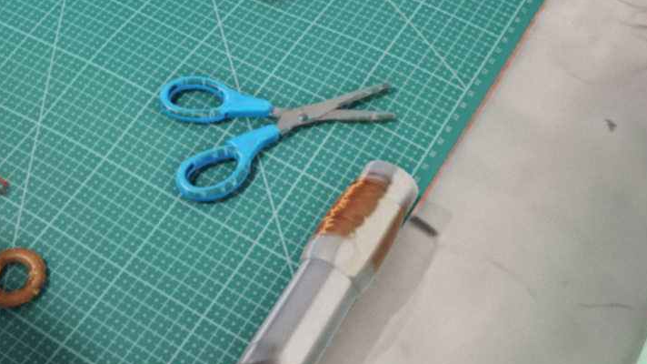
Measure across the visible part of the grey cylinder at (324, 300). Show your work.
True span ≈ 3.2 cm
Edges: (290, 279), (346, 314)
Apparent span = sqrt((346 - 290)^2 + (314 - 279)^2) = 66 px
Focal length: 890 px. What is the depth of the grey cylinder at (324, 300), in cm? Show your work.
Depth = focal length * true span / apparent span = 890 * 3.2 / 66 = 43.2 cm
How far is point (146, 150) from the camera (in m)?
0.524
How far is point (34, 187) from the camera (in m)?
0.516
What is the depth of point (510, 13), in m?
0.573
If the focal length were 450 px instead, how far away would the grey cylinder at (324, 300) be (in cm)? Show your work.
Depth = focal length * true span / apparent span = 450 * 3.2 / 66 = 21.8 cm
